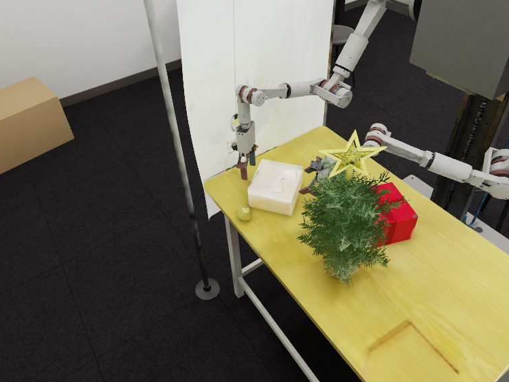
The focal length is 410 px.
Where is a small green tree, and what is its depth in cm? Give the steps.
Location: (352, 231)
Opposite edges: (332, 277), (362, 176)
Apparent size = sqrt((362 - 332)**2 + (277 - 176)**2) = 105 px
Physical size ~ 28.4 cm
Distance from the camera = focal length * physical size / apparent size = 410 * 28.4 / 105 = 110.9 cm
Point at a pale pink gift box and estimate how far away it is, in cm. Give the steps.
Location: (274, 187)
Opposite edges: (269, 210), (280, 162)
Apparent size = sqrt((280 - 269)**2 + (210 - 162)**2) = 49 px
Physical size ~ 18.0 cm
Distance from the camera = focal length * physical size / apparent size = 410 * 18.0 / 49 = 150.6 cm
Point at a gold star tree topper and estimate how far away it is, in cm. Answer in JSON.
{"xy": [363, 155], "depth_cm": 94.5}
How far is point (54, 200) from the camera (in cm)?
259.5
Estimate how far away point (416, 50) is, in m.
1.216
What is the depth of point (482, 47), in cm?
104.4
